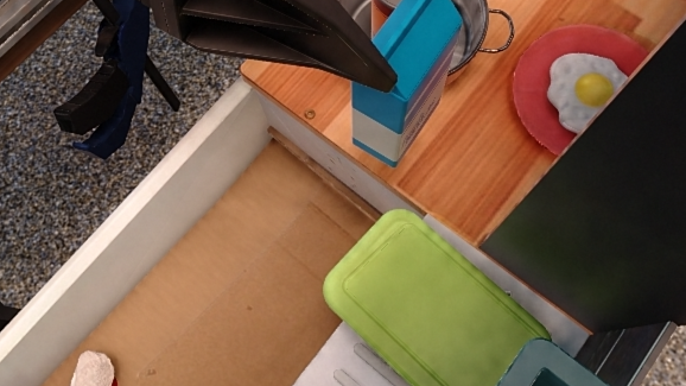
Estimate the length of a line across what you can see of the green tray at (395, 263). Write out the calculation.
Real span ≈ 7.4 cm
Edges: (386, 362), (477, 267)
Span in pixels = √((477 − 386)² + (362 − 267)²) = 132 px
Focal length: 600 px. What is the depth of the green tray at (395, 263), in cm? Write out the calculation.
Distance = focal length × real span ÷ span in pixels = 600 × 7.4 ÷ 132 = 33.6 cm
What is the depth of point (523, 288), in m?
0.351
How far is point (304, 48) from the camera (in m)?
0.218
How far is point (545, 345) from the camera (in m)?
0.173
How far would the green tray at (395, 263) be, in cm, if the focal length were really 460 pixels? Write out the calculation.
Distance = focal length × real span ÷ span in pixels = 460 × 7.4 ÷ 132 = 25.8 cm
